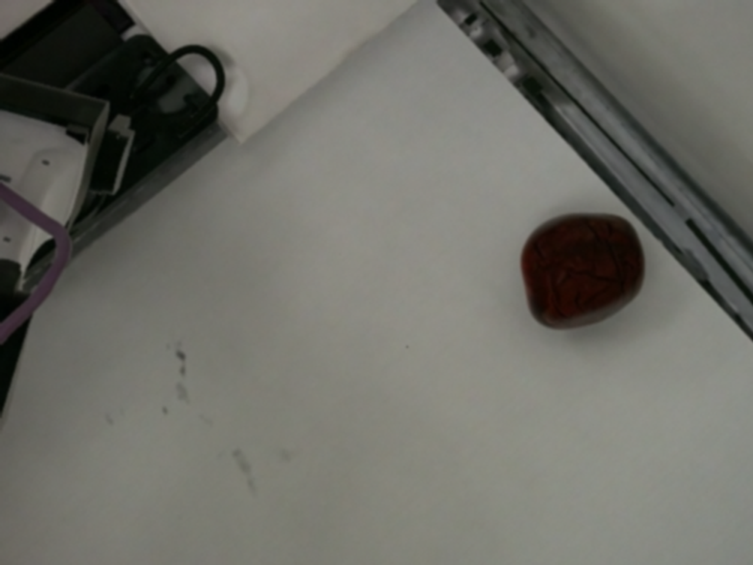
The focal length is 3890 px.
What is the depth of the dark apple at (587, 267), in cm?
218.2
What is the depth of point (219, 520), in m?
2.12
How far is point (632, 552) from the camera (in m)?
2.14
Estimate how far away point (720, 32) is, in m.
2.08
